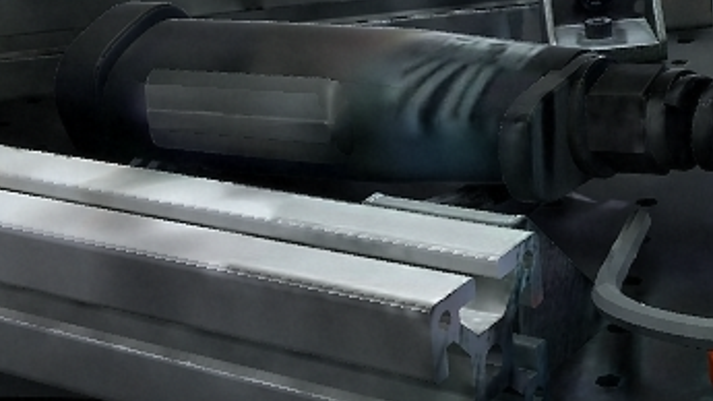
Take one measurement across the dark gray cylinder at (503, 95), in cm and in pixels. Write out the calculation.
Actual size ≈ 3.7 cm
Edges: (495, 183), (509, 39)
Size in the image = sqrt((509 - 495)^2 + (183 - 39)^2) = 145 px
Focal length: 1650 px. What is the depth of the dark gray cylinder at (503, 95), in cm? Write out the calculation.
Distance = focal length * actual size / size in the image = 1650 * 3.7 / 145 = 42.1 cm
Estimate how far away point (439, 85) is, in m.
0.417
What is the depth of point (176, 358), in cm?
34.8
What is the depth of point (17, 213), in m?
0.371
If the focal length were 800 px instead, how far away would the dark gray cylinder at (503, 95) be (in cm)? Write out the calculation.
Distance = focal length * actual size / size in the image = 800 * 3.7 / 145 = 20.4 cm
